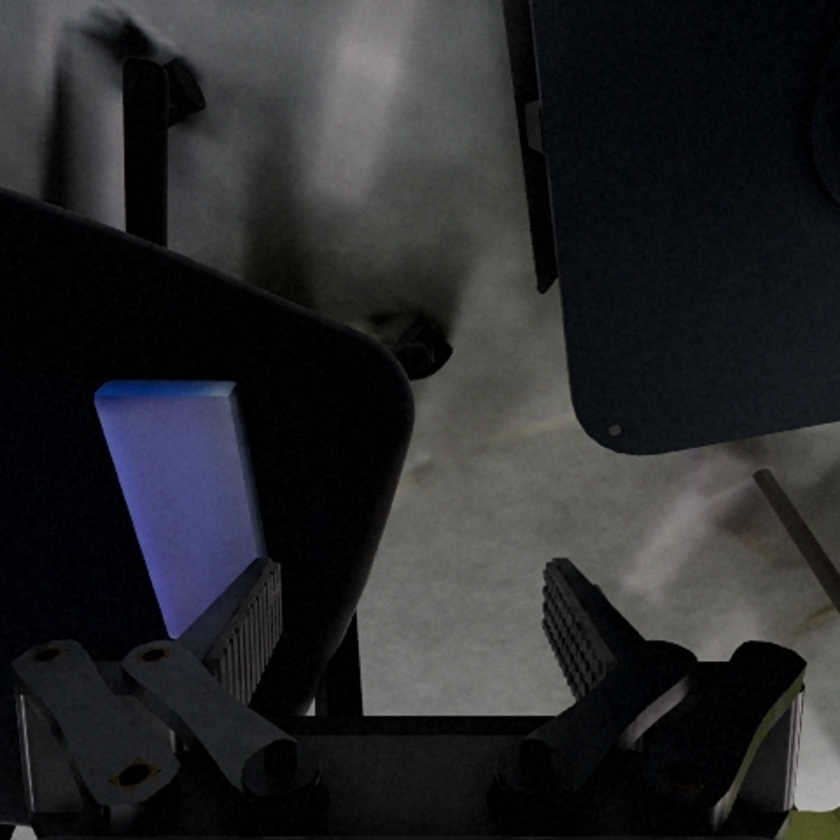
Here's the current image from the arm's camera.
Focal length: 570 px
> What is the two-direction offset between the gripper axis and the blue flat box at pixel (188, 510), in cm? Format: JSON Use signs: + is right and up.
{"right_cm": -10.2, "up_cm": 0.1}
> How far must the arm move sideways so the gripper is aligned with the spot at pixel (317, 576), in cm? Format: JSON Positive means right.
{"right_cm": -5.1}
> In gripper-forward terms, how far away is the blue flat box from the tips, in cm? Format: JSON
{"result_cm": 7.7}
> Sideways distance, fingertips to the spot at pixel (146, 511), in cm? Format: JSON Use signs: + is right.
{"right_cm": -12.2}
